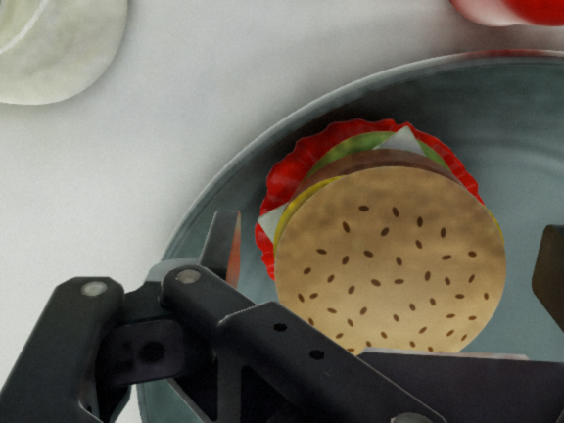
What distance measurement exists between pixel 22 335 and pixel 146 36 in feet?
0.476

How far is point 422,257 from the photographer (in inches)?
5.78

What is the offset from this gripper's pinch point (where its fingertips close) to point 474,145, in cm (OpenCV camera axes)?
(3.8, -2.9, 2.8)

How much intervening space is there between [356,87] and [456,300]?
67mm

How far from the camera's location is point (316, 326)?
0.158m

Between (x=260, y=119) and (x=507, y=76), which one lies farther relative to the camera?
(x=260, y=119)

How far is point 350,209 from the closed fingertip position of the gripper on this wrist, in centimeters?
2.9

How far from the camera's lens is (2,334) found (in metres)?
0.246

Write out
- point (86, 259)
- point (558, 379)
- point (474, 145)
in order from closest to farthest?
point (558, 379) < point (474, 145) < point (86, 259)

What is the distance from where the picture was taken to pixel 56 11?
0.163 meters

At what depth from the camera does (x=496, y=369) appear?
0.316 feet

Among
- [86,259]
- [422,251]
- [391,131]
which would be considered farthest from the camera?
[86,259]

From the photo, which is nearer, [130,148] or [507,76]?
[507,76]

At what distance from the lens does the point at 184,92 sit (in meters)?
0.203

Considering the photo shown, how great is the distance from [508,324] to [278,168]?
11.9 cm

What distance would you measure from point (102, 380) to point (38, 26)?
0.109 metres

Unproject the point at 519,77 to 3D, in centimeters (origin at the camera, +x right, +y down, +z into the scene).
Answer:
(7.8, -4.4, 18.4)

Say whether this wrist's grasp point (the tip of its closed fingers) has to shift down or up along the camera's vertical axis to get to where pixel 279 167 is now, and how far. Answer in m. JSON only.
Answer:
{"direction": "up", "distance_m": 0.020}

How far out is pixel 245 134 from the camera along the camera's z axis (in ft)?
0.683

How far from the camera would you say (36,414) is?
0.078 meters

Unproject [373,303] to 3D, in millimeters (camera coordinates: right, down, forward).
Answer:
(25, 25, 151)

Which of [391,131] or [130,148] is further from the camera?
[130,148]

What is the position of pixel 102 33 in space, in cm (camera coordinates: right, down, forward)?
(-5.9, -5.9, 18.2)

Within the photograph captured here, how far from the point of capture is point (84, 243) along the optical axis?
0.227 metres

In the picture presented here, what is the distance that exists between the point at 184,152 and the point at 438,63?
0.099 meters

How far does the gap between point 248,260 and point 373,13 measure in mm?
103

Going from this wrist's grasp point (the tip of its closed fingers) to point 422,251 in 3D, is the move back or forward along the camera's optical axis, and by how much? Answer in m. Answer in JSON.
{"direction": "back", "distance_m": 0.027}
